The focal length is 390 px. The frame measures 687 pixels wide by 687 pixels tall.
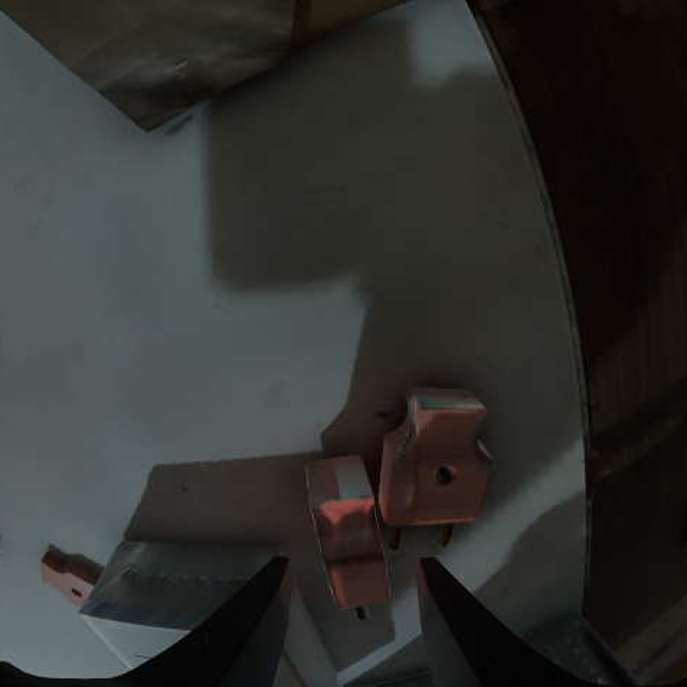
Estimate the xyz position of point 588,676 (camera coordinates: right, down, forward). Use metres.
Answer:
(0.120, 0.178, 0.122)

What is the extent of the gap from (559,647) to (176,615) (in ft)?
0.64

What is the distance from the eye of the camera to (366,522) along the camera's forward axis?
0.326 ft

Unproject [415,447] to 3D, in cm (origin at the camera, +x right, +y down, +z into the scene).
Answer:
(2.0, 2.9, 10.5)

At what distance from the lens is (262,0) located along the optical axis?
2.09 inches

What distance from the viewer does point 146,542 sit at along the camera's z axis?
129mm

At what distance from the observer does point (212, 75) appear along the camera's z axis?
76 mm

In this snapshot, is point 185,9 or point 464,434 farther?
point 464,434

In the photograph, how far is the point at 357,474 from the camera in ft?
0.35

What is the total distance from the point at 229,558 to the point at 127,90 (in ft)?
0.47

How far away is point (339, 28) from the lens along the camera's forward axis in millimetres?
86

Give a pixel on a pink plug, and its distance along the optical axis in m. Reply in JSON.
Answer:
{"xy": [366, 584], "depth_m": 0.098}

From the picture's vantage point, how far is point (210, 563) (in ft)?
0.39

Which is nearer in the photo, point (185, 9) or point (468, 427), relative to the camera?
point (185, 9)

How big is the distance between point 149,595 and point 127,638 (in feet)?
0.06

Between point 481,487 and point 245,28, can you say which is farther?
point 481,487

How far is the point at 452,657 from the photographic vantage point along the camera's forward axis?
5.9cm

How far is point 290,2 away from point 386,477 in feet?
0.41
